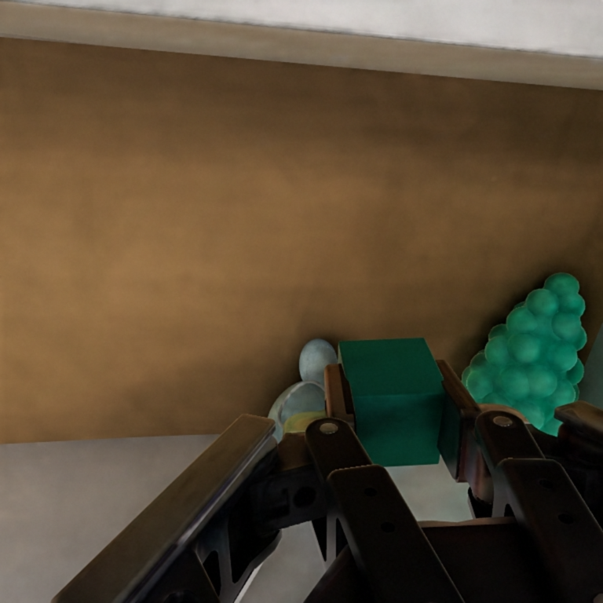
### Which is nearer to us in this shot, pixel [523, 3] or pixel [419, 362]?
pixel [523, 3]

### Which is nearer to us in this shot, pixel [256, 331] or pixel [250, 14]?
pixel [250, 14]

### Which is nearer to us in this shot, pixel [503, 83] or pixel [531, 560]?
pixel [531, 560]

### Could you work out the distance between pixel [523, 3] and pixel [419, 362]?
9.9 cm

### How far off is pixel [504, 526] from whoever took this picture?
9.5 cm

### Now find how far pixel [503, 83] is from pixel [250, 14].
10.4 cm

